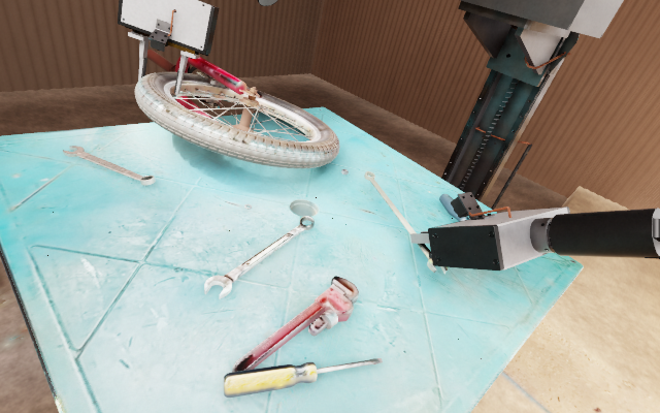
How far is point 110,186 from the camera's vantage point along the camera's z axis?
551 mm

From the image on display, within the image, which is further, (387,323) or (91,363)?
(387,323)

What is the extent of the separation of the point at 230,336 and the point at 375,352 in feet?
0.548

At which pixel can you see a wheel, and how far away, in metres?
(300, 156), 0.606 metres

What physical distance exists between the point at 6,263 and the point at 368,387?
429 mm

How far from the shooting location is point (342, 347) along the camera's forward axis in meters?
0.408

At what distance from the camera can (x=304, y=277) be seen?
484mm

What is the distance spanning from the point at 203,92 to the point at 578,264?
33.26 inches

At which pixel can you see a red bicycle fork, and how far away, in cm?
[204,65], 75.1 cm

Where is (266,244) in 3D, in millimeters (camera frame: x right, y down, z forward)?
(-94, 56, 521)

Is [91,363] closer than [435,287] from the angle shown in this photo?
Yes

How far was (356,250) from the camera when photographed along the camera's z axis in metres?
0.554

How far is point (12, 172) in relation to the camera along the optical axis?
52.7 cm

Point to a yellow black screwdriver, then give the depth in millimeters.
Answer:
[263, 375], 338 millimeters

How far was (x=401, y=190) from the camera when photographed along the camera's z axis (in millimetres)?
747

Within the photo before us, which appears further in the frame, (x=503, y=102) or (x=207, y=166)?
(x=503, y=102)

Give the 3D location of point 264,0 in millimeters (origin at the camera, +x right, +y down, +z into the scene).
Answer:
(-169, -532, 912)

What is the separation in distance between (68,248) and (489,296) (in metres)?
0.580

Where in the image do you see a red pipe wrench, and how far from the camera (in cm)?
(332, 311), 42.1 cm

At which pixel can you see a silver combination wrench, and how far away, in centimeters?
(266, 252), 49.7 centimeters

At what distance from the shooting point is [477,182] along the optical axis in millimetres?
1058

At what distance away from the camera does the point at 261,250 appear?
508mm
